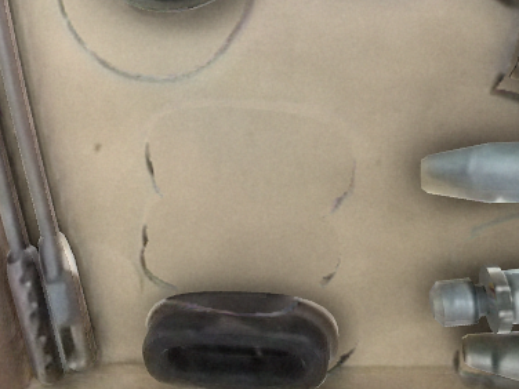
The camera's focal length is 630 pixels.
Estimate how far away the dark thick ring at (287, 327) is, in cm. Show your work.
Actual size ~ 4.8 cm
Edge pixels: (145, 338), (337, 349)
Size in pixels = sqrt((337 - 145)**2 + (349 - 338)**2) = 192 px
Depth = focal length * actual size / size in pixels = 630 * 4.8 / 192 = 15.8 cm
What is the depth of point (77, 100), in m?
0.16
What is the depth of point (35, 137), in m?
0.16
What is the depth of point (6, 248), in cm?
17.6
